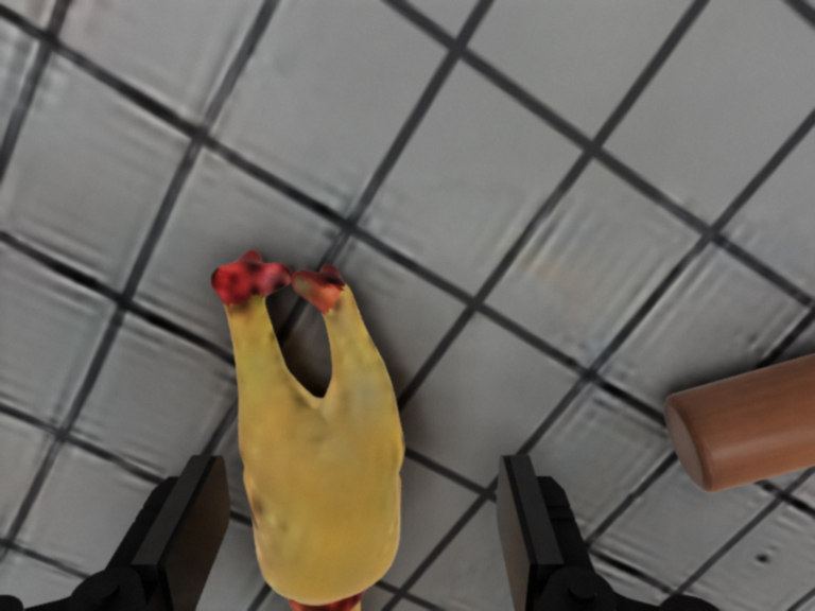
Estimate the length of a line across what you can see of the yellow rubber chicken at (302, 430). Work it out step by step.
Actual size ~ 3.9 cm
Edge pixels: (238, 441), (398, 415)
Apparent size = sqrt((398 - 238)**2 + (441 - 415)**2) = 162 px
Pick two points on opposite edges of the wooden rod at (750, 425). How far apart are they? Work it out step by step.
Actual size ~ 2.6 cm
Edge pixels: (736, 375), (766, 479)
Apparent size = sqrt((766 - 736)**2 + (479 - 375)**2) = 108 px
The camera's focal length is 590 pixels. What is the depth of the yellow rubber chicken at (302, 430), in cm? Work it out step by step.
Depth = focal length * actual size / apparent size = 590 * 3.9 / 162 = 14.2 cm
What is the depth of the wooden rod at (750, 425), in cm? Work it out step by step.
Depth = focal length * actual size / apparent size = 590 * 2.6 / 108 = 14.2 cm
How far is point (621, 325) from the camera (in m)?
0.155
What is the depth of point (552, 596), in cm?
10.5
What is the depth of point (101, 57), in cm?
12.9
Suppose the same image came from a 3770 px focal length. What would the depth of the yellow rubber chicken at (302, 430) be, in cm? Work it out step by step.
Depth = focal length * actual size / apparent size = 3770 * 3.9 / 162 = 90.8 cm
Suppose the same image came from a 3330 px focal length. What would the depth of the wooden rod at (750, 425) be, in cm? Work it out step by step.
Depth = focal length * actual size / apparent size = 3330 * 2.6 / 108 = 80.2 cm
